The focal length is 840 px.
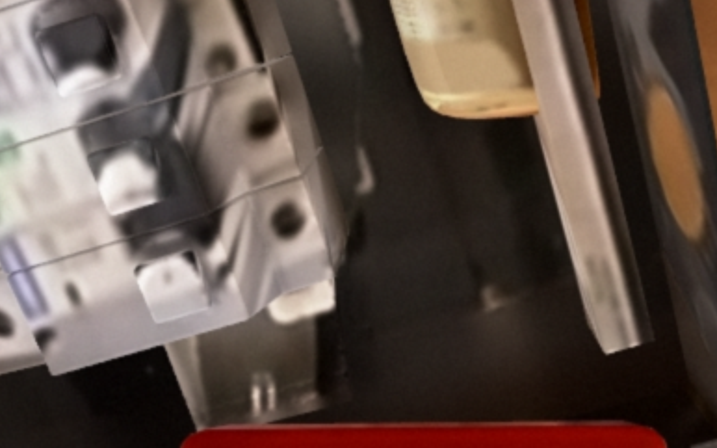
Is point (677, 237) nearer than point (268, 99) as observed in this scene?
No

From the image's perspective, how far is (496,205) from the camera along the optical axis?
0.698 ft

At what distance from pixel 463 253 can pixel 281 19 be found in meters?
0.073

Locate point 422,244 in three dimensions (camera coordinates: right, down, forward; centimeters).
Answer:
(1.7, 0.5, 21.6)

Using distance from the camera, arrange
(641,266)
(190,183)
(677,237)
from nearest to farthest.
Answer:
(190,183) → (677,237) → (641,266)

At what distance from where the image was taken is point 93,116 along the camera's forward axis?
0.157 m

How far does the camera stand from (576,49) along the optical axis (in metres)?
0.180

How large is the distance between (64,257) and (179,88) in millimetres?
40

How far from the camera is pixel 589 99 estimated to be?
182 mm

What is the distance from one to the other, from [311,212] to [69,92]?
1.96 inches

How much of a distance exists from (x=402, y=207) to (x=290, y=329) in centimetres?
4.2

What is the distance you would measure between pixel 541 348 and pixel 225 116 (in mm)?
108

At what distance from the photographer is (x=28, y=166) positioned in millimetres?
160

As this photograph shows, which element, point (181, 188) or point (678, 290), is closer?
point (181, 188)

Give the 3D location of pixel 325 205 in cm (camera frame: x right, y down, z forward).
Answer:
(-0.7, -0.4, 18.6)

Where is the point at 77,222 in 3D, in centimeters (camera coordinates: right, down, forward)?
(-5.3, 0.0, 16.2)

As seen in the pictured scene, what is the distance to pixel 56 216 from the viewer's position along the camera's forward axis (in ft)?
0.532

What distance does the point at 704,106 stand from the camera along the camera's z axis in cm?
14.9

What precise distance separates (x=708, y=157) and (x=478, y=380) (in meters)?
0.095

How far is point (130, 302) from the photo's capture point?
16.6cm

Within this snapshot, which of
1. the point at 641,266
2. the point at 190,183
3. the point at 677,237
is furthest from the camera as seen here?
the point at 641,266

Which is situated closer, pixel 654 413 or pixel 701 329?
pixel 701 329

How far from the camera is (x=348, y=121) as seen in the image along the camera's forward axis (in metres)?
0.209
